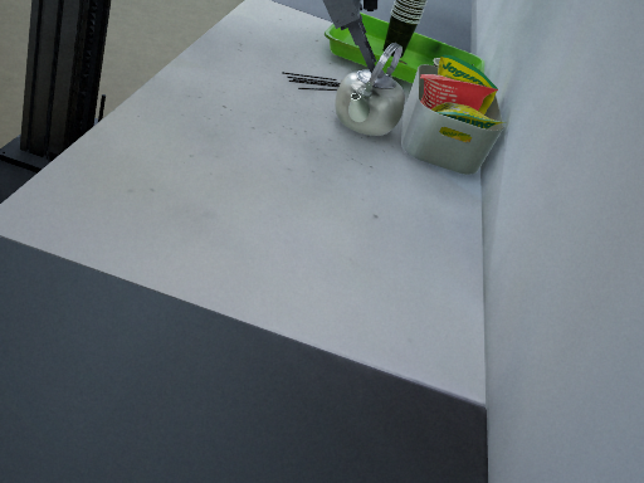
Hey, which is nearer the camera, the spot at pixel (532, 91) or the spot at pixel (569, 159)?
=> the spot at pixel (569, 159)
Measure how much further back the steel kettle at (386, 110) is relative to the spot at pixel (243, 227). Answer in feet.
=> Around 1.1 ft deeper.
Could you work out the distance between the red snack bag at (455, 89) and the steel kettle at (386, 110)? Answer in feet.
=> Straight line: 0.5 ft.
